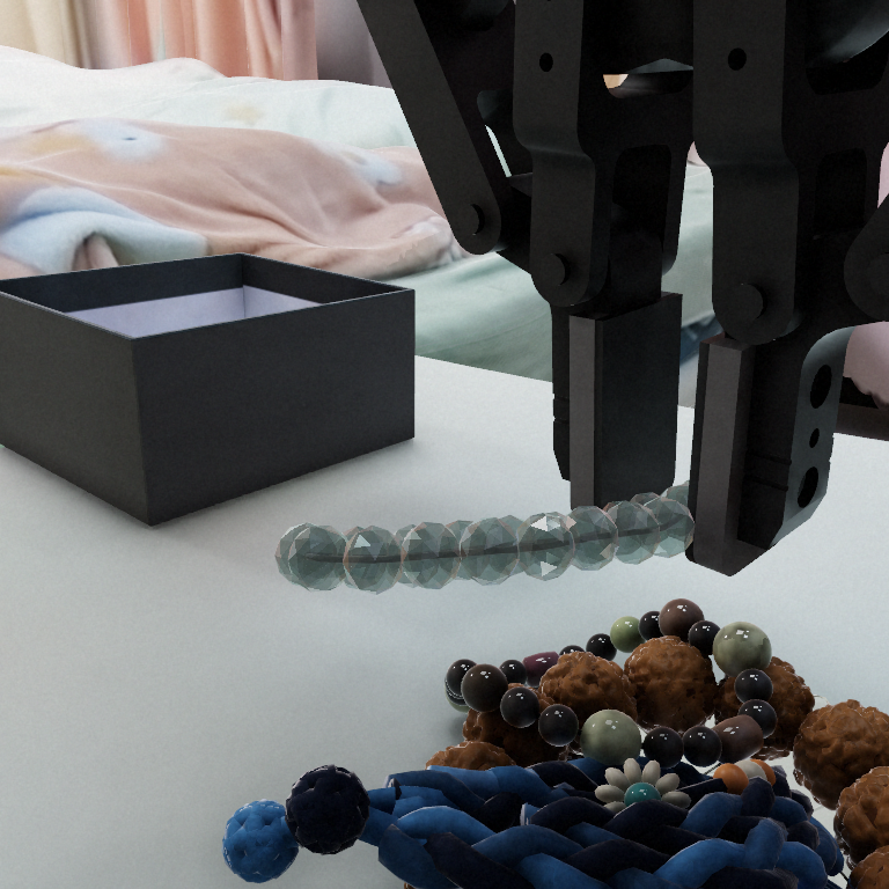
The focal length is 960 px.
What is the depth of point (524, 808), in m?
0.139
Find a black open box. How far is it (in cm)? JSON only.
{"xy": [120, 402], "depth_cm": 28.4}
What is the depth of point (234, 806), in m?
0.180
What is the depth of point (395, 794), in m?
0.138
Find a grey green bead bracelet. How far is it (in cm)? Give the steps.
Pixel: (515, 548)
Edge pixels: (277, 567), (694, 522)
Size in pixels = √((694 - 277)² + (567 - 522)²) = 419 px
Real size ≈ 6.0 cm
Depth = focal length · real size / size in pixels = 960 · 6.0 / 419 = 13.7 cm
